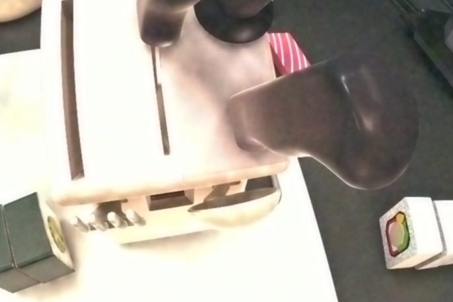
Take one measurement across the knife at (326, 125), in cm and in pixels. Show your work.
Actual span: about 1.6 cm
Endpoints: (307, 66), (346, 183)
Span in the image = sqrt((346 - 307)^2 + (183 - 66)^2) = 123 px
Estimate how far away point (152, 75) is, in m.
0.083
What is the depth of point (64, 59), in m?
0.081
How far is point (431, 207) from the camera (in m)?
0.169
